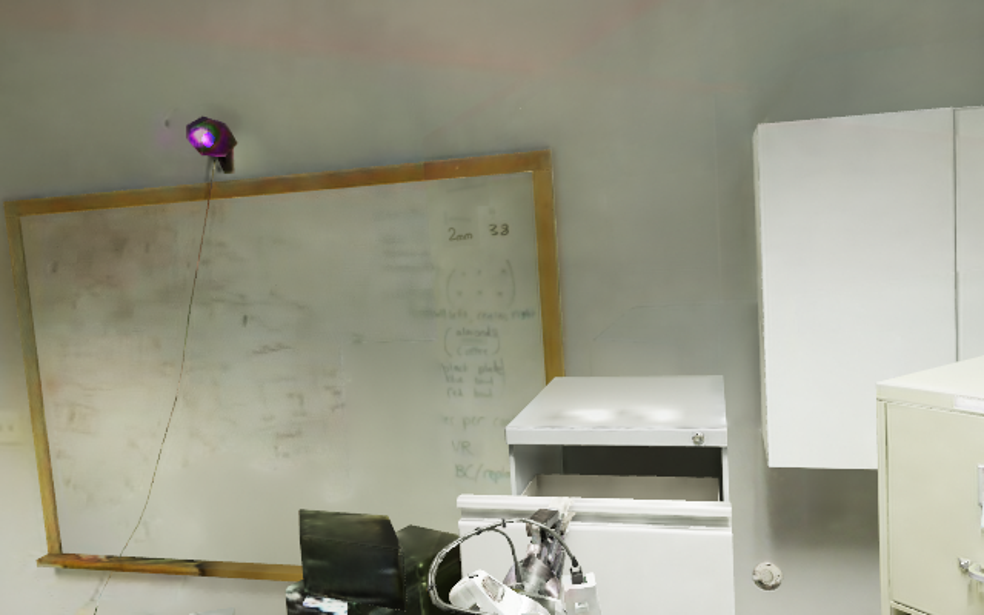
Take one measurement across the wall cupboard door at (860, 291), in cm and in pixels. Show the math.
True span ~ 75.6 cm
Opposite edges: (854, 115), (866, 468)
Span in the image = sqrt((866 - 854)**2 + (468 - 115)**2) = 353 px
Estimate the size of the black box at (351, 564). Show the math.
True span ~ 20.8 cm
Opposite edges: (349, 600), (356, 513)
Span in the image = sqrt((356 - 349)**2 + (600 - 513)**2) = 87 px
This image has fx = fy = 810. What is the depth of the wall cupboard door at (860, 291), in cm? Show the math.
Distance from the camera = focal length * true span / span in the image = 810 * 75.6 / 353 = 173.5 cm
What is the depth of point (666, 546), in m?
1.095
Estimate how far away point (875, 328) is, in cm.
172.9
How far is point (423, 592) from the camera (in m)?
1.956
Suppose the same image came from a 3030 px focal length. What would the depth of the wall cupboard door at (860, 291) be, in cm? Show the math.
Distance from the camera = focal length * true span / span in the image = 3030 * 75.6 / 353 = 648.9 cm
